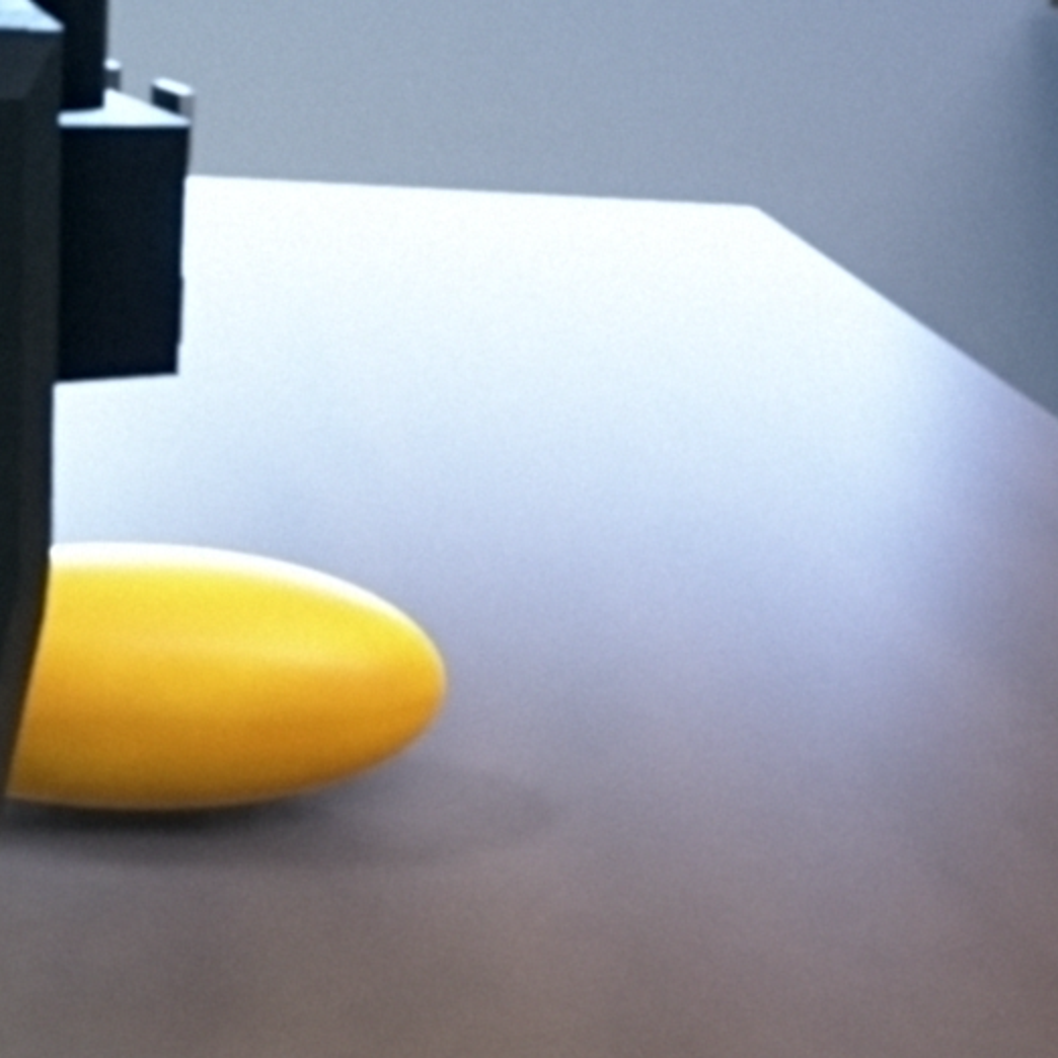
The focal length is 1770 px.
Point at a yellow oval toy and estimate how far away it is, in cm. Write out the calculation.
Pixel: (339, 669)
Opposite edges: (220, 804), (239, 555)
Span in the image = sqrt((239 - 220)^2 + (804 - 555)^2) = 250 px
Actual span ≈ 2.1 cm
Distance = focal length * actual span / span in the image = 1770 * 2.1 / 250 = 14.9 cm
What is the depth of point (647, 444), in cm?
26.4
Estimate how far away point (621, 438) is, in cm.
26.6
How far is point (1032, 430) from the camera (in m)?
0.284
